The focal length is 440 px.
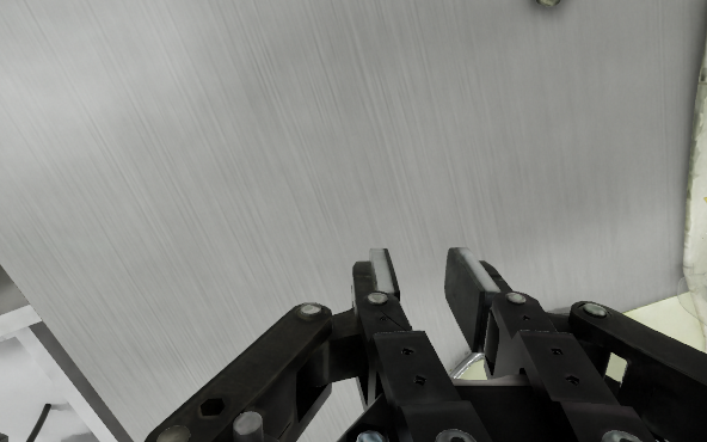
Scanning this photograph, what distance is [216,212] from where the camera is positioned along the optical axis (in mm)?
317

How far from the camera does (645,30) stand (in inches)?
12.74

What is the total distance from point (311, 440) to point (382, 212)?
0.774ft

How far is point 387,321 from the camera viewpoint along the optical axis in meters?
0.111

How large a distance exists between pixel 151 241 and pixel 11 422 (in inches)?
18.45

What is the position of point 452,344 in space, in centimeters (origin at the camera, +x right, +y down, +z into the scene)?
(8.8, 11.1, 39.9)

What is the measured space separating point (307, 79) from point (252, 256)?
0.136 metres

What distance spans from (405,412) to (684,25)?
38.1cm

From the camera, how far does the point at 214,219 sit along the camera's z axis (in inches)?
12.54

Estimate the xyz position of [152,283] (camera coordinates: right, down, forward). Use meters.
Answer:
(-0.155, 0.048, 0.328)

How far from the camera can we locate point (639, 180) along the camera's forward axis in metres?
0.369

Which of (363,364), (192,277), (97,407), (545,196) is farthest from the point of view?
(97,407)

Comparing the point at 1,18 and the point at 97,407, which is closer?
the point at 1,18

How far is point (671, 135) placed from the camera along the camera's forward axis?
0.358m

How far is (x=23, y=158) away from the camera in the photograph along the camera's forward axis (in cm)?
28.1

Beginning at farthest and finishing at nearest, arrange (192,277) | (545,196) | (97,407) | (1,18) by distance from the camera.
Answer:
(97,407) → (545,196) → (192,277) → (1,18)

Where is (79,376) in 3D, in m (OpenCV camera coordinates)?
(-0.285, 0.162, 0.440)

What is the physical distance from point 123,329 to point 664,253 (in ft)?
1.520

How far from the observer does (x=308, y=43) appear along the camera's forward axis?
11.31 inches

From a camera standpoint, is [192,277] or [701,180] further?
[701,180]

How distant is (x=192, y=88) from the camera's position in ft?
0.933

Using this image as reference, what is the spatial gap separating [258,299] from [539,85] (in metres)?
0.265
